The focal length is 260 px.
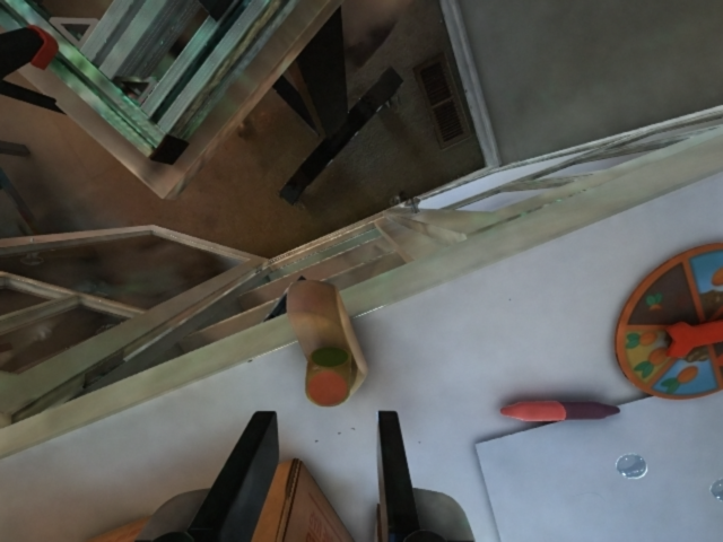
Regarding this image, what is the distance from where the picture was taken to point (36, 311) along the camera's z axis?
1.469ft

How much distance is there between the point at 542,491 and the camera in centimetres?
18.0

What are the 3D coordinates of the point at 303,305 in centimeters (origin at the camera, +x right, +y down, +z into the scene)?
(-2.8, 1.7, 12.5)

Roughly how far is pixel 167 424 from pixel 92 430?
0.159 feet

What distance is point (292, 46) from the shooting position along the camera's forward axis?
1.032 feet

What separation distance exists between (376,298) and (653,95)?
0.78 meters

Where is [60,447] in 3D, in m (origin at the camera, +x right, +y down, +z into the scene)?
(-0.194, 0.114, 0.167)

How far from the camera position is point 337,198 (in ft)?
3.85

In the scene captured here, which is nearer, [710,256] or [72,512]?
[710,256]

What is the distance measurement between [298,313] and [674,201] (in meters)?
0.20

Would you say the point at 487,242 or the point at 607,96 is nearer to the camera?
the point at 487,242

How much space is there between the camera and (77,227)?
1.20 meters

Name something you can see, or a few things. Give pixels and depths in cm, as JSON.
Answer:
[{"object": "red purple crayon", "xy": [563, 408], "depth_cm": 15.6}, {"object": "small wooden block", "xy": [332, 361], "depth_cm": 11.3}, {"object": "clear small disc", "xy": [638, 465], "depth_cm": 16.6}, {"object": "curved wooden toy", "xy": [315, 308], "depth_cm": 12.5}]

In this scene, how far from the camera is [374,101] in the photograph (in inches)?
37.26

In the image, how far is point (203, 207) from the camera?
1180mm

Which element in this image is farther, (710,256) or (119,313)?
(119,313)

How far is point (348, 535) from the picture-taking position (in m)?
0.19

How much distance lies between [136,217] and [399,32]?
4.531ft
